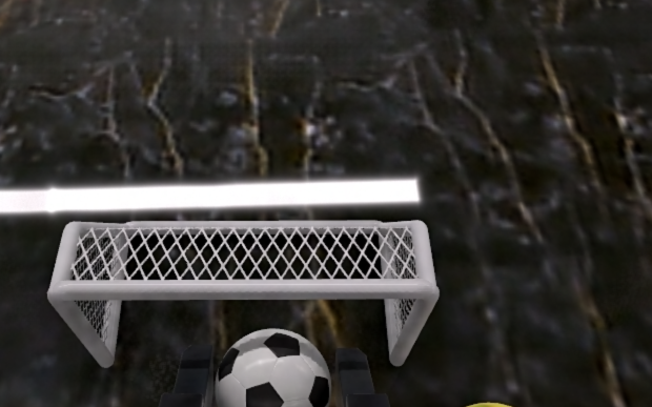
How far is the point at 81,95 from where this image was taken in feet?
0.980

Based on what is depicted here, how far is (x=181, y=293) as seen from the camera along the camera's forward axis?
0.173 m

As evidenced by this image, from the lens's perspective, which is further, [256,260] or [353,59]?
[353,59]

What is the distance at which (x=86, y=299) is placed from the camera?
172 millimetres

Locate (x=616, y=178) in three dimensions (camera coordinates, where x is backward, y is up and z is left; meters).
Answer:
(-0.292, 0.011, -0.128)

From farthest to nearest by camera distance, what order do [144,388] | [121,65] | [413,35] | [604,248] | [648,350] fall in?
[413,35] → [121,65] → [604,248] → [648,350] → [144,388]

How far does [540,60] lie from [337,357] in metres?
0.205

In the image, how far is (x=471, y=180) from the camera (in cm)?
28.6

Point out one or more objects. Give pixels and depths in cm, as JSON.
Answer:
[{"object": "white soccer goal", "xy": [70, 311], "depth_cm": 18.1}, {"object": "soccer ball", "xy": [265, 384], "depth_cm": 17.5}]

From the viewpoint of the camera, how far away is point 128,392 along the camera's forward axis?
0.224 m

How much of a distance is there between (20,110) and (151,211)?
0.087 metres

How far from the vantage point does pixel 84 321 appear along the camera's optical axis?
192 millimetres

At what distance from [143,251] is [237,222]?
0.041 metres

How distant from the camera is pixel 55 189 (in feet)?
0.884

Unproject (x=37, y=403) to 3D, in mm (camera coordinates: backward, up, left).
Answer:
(-220, -73, 106)

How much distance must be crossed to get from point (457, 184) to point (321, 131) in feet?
0.217

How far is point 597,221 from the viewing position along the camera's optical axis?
0.914 feet

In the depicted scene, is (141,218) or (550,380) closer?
(550,380)
